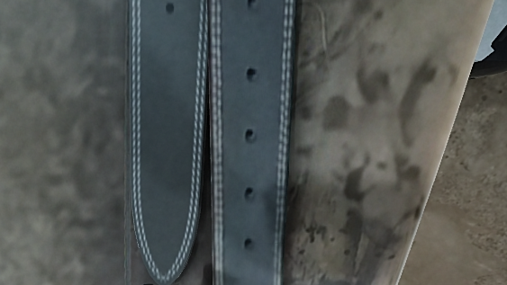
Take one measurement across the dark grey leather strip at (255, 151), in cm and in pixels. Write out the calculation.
True size ≈ 3.4 cm
Endpoints: (210, 151), (289, 151)
Apparent size = 289 - 210 = 79 px
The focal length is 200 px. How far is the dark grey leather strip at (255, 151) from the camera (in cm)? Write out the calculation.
Distance from the camera = focal length · true size / apparent size = 200 · 3.4 / 79 = 8.6 cm
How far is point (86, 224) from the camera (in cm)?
10.6
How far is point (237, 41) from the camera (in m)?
0.079
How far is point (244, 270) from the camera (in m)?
0.097
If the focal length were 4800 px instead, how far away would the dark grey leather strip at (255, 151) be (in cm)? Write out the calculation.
Distance from the camera = focal length · true size / apparent size = 4800 · 3.4 / 79 = 206.6 cm
